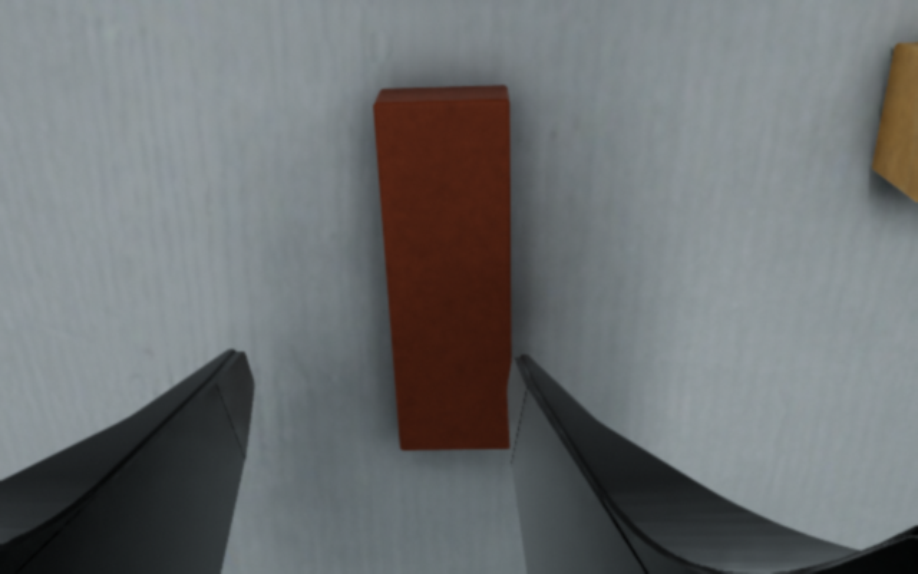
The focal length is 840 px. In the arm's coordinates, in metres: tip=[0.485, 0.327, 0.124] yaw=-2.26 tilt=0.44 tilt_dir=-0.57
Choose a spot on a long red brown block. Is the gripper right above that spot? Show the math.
Long red brown block: at (442, 134)
Spot straight below the gripper: (400, 230)
Error right in the picture ≈ 0.009 m
Error up in the picture ≈ 0.022 m
Picture right, in the arm's axes = (cos(yaw), sin(yaw)) = (cos(-2.26), sin(-2.26)) = (-0.636, -0.772)
Picture up, in the arm's axes = (-sin(yaw), cos(yaw)) = (0.772, -0.636)
Move = error right × picture right + error up × picture up = 0.009 × (-0.636, -0.772) + 0.022 × (0.772, -0.636) = (0.011, -0.021) m
Target = tip + move = (0.485, 0.327) + (0.011, -0.021) = (0.496, 0.306) m
Length of the move = √(0.011² + (-0.021)²) = 0.024 m
Lined up (within 0.02 m)? 0.024 ≥ 0.02, so no
